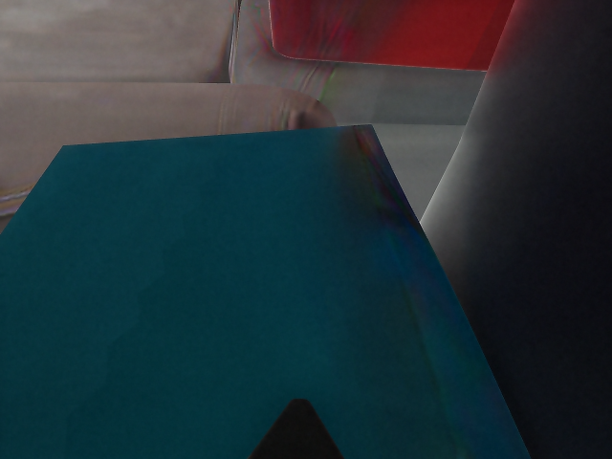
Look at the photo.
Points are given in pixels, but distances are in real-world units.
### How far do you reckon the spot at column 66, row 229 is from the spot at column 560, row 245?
They're about 15 centimeters apart.

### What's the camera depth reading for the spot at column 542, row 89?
8 centimeters, roughly.

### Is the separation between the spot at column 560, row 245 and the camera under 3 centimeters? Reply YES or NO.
NO

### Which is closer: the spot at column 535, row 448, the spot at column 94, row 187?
Pretty sure it's the spot at column 535, row 448.

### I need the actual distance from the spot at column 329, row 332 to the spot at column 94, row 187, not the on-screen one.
Straight line: 11 centimeters.

